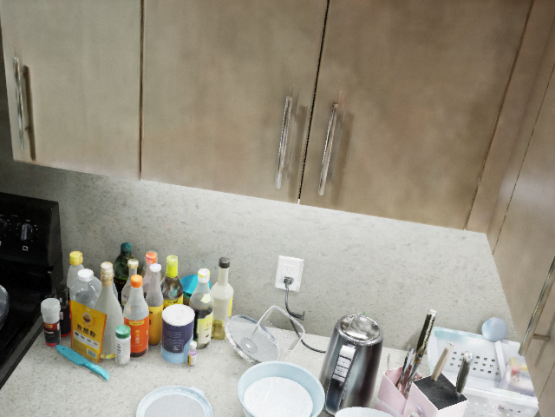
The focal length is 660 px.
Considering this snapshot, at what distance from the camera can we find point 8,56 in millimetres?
1384

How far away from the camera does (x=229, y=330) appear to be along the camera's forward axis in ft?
5.949

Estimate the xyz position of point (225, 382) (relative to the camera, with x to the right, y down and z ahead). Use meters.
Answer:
(-0.142, 0.471, 1.777)

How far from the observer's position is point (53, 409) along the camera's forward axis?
162.5 centimetres

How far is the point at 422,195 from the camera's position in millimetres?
1421

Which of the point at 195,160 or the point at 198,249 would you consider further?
the point at 198,249

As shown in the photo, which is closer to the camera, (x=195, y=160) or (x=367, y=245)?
(x=195, y=160)

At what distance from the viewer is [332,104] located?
131.3cm

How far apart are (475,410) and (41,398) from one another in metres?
1.125

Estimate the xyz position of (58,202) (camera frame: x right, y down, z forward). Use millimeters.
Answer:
(-618, -16, 1843)

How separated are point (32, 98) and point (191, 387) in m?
0.832

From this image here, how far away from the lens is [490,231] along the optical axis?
1.414 m

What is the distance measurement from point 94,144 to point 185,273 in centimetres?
60.5

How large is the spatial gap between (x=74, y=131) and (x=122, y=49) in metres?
0.230

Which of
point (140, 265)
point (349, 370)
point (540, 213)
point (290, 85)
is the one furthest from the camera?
point (140, 265)

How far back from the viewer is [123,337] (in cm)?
173.6

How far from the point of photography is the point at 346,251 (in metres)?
1.842
